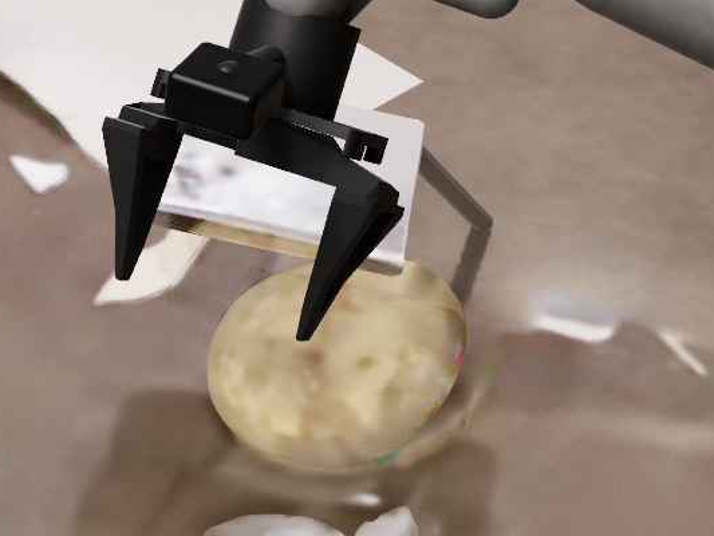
From the viewpoint of this photo, the spot at pixel [437, 282] is 3.11 m away.
The depth of the spot at pixel [294, 323] is 3.01 m.
The camera is separated from the spot at pixel [371, 347] by 3.00 m.
The spot at pixel [324, 272] is at a depth of 1.37 m.
